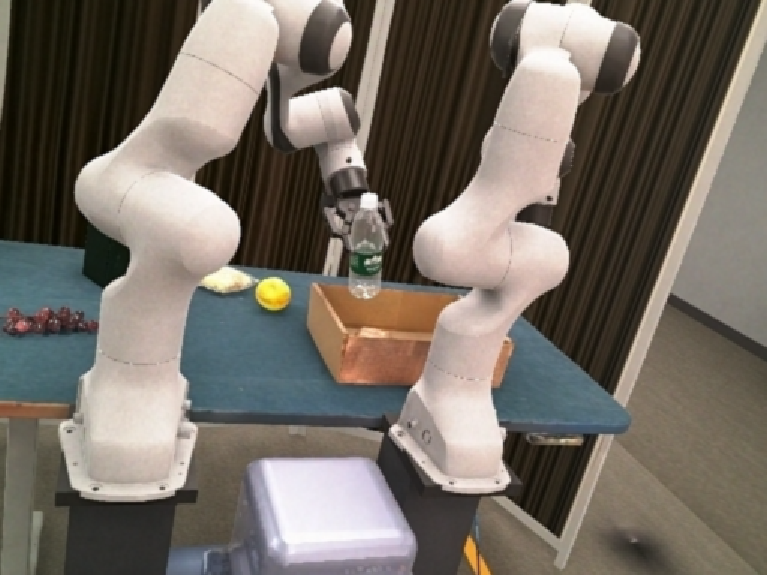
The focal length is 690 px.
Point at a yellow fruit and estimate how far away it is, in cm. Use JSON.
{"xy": [268, 297], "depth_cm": 153.1}
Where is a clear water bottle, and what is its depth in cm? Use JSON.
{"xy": [370, 277], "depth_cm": 137.2}
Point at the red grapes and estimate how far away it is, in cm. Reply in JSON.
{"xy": [62, 319], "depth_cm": 125.6}
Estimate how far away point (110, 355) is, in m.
0.911
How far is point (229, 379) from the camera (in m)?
1.240
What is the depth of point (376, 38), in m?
2.032
